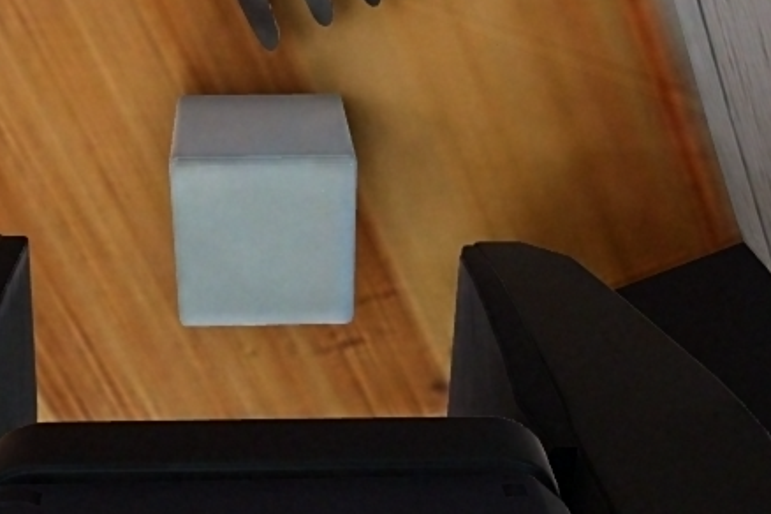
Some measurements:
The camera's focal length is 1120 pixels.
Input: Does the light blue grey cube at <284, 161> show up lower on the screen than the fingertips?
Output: No
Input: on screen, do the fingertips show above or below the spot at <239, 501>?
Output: Above
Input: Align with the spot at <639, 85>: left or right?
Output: Right
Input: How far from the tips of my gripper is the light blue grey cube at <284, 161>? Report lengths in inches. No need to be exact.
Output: 1in
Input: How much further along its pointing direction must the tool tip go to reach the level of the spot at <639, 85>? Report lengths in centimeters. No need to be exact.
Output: 4cm
